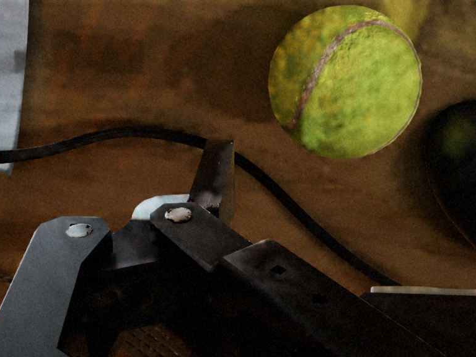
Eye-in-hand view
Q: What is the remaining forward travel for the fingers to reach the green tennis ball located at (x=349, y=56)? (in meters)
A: approx. 0.060 meters
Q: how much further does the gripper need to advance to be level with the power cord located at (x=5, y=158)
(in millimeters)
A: approx. 100 millimeters
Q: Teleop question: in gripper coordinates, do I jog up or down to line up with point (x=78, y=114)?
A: down
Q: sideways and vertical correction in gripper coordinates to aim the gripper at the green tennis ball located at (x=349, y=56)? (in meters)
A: left: 0.004 meters, up: 0.012 meters
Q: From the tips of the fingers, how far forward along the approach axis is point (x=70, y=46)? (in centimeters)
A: approx. 11.8 centimeters
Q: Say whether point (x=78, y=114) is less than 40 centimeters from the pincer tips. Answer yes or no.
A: yes
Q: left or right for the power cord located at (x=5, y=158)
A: left
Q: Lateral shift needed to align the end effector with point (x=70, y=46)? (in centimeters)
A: left: 12.6 centimeters
